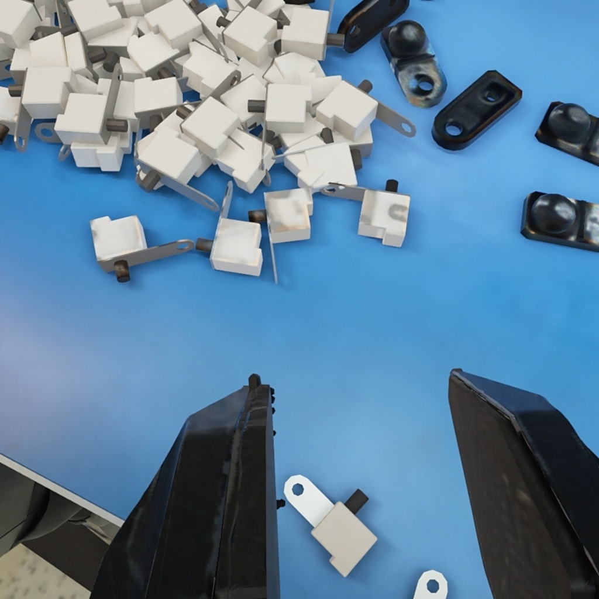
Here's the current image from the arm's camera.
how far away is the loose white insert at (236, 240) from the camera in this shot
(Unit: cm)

It's 22.8 cm away.

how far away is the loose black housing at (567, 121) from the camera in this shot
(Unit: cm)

It's 24.5 cm away.

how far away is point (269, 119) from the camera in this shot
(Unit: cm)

It's 23.3 cm away.

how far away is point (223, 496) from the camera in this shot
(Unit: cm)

It's 6.5 cm away.

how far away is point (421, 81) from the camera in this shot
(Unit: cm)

It's 26.2 cm away.

